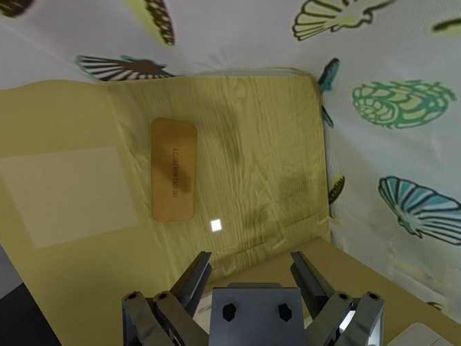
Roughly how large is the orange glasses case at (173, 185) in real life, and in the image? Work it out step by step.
Real size ≈ 16.1 cm
Edge pixels: (173, 118), (173, 222)
Size in pixels = 222 − 118 = 104 px
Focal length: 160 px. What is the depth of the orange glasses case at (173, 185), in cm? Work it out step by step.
Depth = focal length × real size ÷ size in pixels = 160 × 16.1 ÷ 104 = 24.8 cm
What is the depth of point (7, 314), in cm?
38.7
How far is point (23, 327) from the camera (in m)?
0.361
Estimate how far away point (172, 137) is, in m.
0.235
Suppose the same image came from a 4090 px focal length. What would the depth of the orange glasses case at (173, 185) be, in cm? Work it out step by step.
Depth = focal length × real size ÷ size in pixels = 4090 × 16.1 ÷ 104 = 633.2 cm
